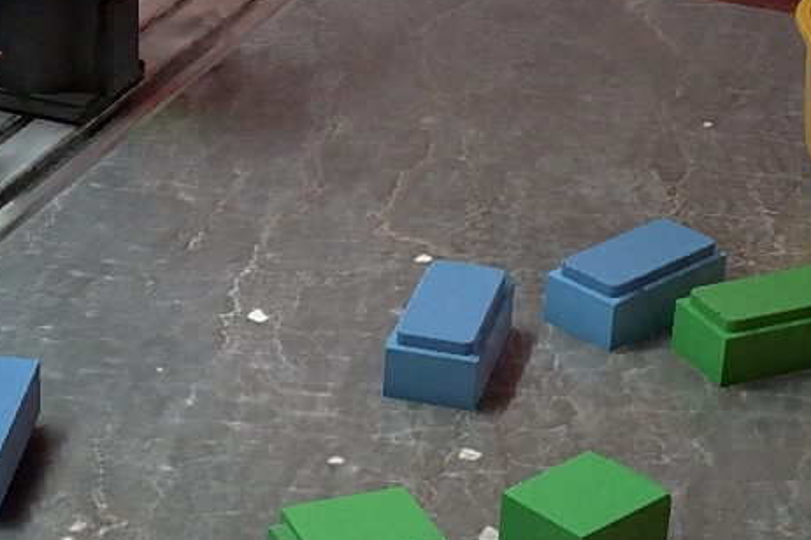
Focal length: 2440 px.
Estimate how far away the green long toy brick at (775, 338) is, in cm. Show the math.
Actual span ≈ 3.7 cm
Endpoints: (763, 275), (783, 374)
Apparent span = √((783 - 763)² + (374 - 275)²) = 101 px
Depth = focal length · actual span / apparent span = 2440 · 3.7 / 101 = 89.4 cm
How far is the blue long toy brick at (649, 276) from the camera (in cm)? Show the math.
Actual span ≈ 6.8 cm
Endpoints: (549, 323), (714, 246)
Apparent span = √((714 - 549)² + (323 - 246)²) = 182 px
Depth = focal length · actual span / apparent span = 2440 · 6.8 / 182 = 91.2 cm
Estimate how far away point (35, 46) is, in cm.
100.5
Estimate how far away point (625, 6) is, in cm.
117.6
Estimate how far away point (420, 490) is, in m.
0.770
